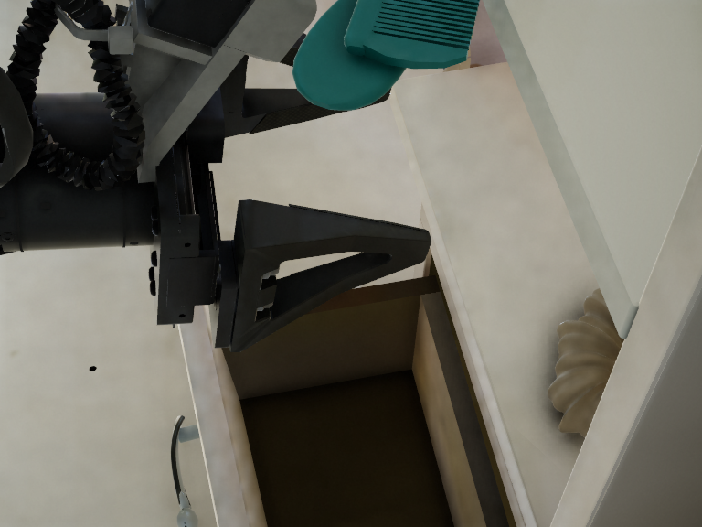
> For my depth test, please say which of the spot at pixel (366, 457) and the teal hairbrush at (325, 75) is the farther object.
spot at pixel (366, 457)
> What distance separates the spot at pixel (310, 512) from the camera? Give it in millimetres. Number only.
645
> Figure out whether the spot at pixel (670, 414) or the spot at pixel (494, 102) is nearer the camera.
spot at pixel (670, 414)
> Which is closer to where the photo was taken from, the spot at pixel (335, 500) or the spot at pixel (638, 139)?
spot at pixel (638, 139)
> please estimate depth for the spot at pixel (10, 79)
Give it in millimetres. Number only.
402
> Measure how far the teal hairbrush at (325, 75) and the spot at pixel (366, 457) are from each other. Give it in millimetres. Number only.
374
